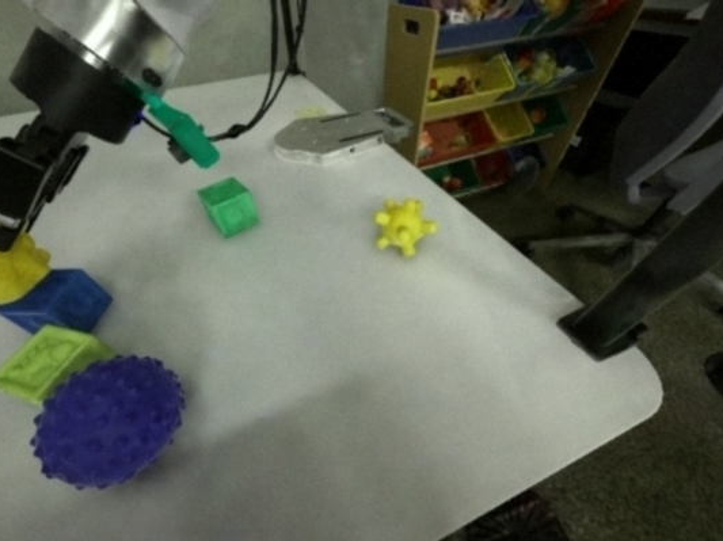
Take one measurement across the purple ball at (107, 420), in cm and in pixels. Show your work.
True size ~ 7.8 cm
Opposite edges: (82, 370), (134, 474)
Size in pixels = sqrt((134 - 82)**2 + (474 - 370)**2) = 116 px
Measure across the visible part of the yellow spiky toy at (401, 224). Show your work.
True size ~ 7.6 cm
Opposite edges: (380, 248), (423, 202)
Size in pixels = sqrt((423 - 380)**2 + (248 - 202)**2) = 63 px
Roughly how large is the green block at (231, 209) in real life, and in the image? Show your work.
True size ~ 7.4 cm
Opposite edges: (218, 182), (242, 231)
Size in pixels = sqrt((242 - 218)**2 + (231 - 182)**2) = 55 px
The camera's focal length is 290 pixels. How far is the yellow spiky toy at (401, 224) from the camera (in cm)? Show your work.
Distance = focal length * true size / size in pixels = 290 * 7.6 / 63 = 35.0 cm
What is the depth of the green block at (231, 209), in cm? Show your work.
Distance = focal length * true size / size in pixels = 290 * 7.4 / 55 = 39.0 cm
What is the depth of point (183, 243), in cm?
40.2
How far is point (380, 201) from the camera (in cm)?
44.4
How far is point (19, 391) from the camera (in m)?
0.212
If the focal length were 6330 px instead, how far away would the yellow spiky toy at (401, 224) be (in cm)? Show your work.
Distance = focal length * true size / size in pixels = 6330 * 7.6 / 63 = 763.6 cm
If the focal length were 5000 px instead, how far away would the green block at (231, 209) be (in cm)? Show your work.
Distance = focal length * true size / size in pixels = 5000 * 7.4 / 55 = 672.7 cm
